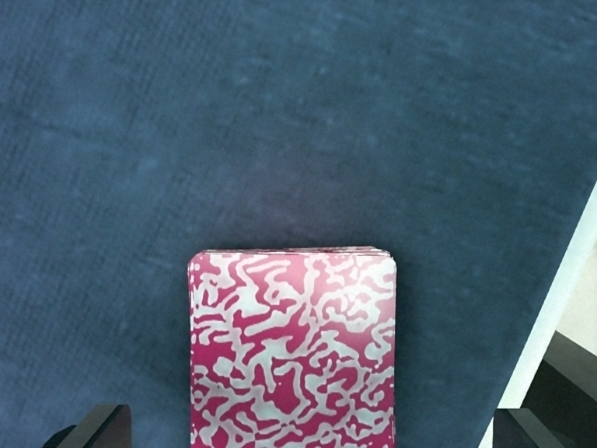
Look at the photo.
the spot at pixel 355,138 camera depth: 18.6cm
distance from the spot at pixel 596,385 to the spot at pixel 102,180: 38.8cm
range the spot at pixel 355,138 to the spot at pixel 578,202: 7.2cm
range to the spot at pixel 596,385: 42.9cm
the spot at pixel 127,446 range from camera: 14.0cm
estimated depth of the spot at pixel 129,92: 18.6cm
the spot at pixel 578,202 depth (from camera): 18.7cm
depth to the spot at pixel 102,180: 18.8cm
